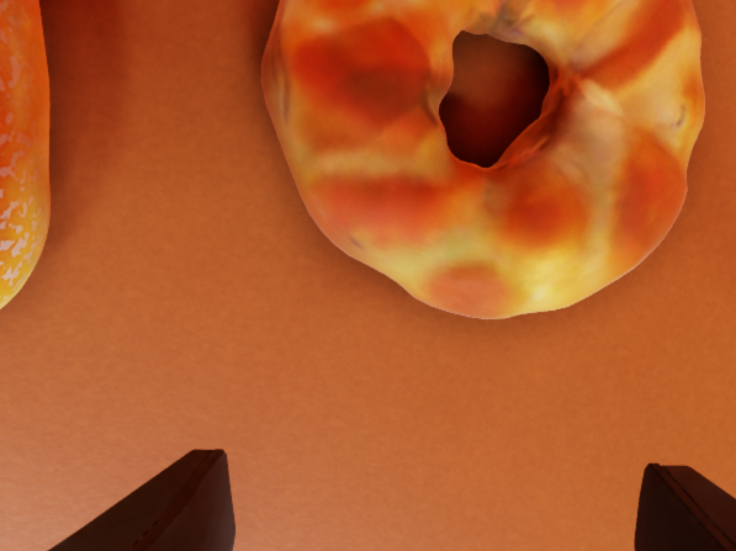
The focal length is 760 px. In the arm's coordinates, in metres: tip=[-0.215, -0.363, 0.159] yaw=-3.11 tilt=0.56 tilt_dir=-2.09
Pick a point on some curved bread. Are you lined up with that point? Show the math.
Curved bread: pixel (363, 65)
Spot straight below the gripper: (318, 384)
Offset right in the image ≈ 0.003 m
Offset up in the image ≈ 0.070 m
Image right, in the arm's axes = (cos(yaw), sin(yaw)) = (cos(-3.11), sin(-3.11)) = (-1.000, -0.032)
Image up, in the arm's axes = (-sin(yaw), cos(yaw)) = (0.032, -1.000)
Move = offset right × image right + offset up × image up = 0.003 × (-1.000, -0.032) + 0.070 × (0.032, -1.000) = (-0.001, -0.070) m
Target = tip + move = (-0.215, -0.363) + (-0.001, -0.070) = (-0.216, -0.433) m
Distance to move = √((-0.001)² + (-0.070)²) = 0.070 m
Lined up (within 0.02 m)? 0.070 ≥ 0.02, so no
